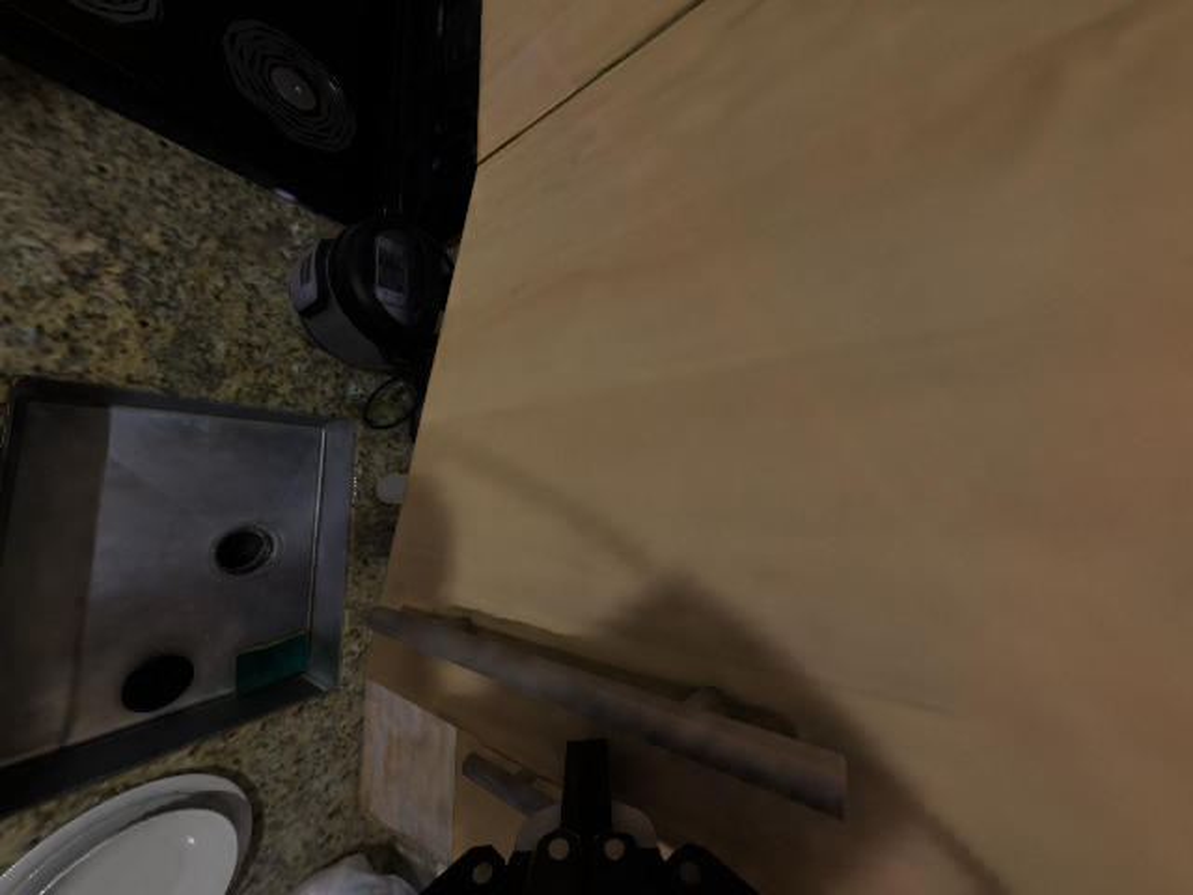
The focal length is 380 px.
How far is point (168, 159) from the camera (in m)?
0.590
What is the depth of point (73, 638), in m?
0.580
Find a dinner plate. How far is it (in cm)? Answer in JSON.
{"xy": [228, 791], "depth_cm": 58.2}
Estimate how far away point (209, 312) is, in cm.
61.7
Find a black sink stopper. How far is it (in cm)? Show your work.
Pixel: (144, 687)
Edge pixels: (145, 660), (167, 704)
Size in pixels = √((167 - 145)² + (704 - 660)²) = 49 px
Real size ≈ 8.4 cm
Distance from the camera = focal length · real size / size in pixels = 380 · 8.4 / 49 = 65.1 cm
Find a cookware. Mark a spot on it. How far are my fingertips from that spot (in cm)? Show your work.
Where the fingertips would meet: at (587, 766), depth ≈ 13.6 cm
Cookware: at (418, 278), depth ≈ 65.4 cm
Ahead = object depth - fingertip depth = 65.4 - 13.6 = 51.8 cm
Right of the fingertips ≈ -30.2 cm
Down from the fingertips ≈ -40.4 cm
Straight-line distance = √(ahead² + right² + down²) = √(51.8² + (-30.2)² + (-40.4)²) = 72.3 cm
